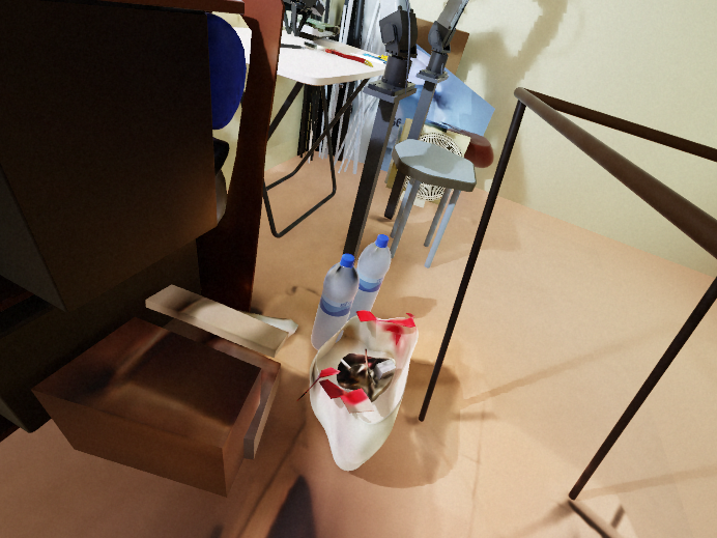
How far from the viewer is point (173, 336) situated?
2.105ft

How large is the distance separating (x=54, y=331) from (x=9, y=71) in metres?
0.393

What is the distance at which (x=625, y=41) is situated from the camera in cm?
156.7

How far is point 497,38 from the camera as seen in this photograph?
174.6 cm

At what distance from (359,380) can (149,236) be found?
0.498 metres

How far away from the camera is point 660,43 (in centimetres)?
152.4

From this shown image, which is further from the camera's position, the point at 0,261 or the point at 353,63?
the point at 353,63

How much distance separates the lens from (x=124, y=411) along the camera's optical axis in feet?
1.728

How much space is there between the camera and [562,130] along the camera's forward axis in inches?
14.77

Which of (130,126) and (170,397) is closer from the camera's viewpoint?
(130,126)

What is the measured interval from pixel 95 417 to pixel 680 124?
2473mm

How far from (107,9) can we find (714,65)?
227.7cm

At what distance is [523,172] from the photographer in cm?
202.5

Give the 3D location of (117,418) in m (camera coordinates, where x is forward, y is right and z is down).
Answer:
(0.524, -0.369, 0.229)

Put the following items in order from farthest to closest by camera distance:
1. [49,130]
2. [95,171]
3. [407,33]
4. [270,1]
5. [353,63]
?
[353,63] → [407,33] → [270,1] → [95,171] → [49,130]

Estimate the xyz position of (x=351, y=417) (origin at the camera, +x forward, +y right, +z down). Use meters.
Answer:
(0.628, -0.012, 0.275)

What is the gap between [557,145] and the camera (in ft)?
6.185
